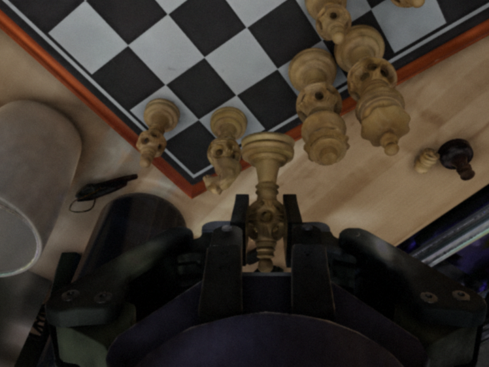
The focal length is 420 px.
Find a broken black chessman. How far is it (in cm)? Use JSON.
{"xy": [452, 151], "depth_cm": 38.5}
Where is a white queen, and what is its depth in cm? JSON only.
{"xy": [320, 103], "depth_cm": 26.8}
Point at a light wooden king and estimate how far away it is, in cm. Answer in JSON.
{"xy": [365, 61], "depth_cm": 26.1}
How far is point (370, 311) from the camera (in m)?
0.123
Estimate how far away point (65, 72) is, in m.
0.321
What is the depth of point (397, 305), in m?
0.131
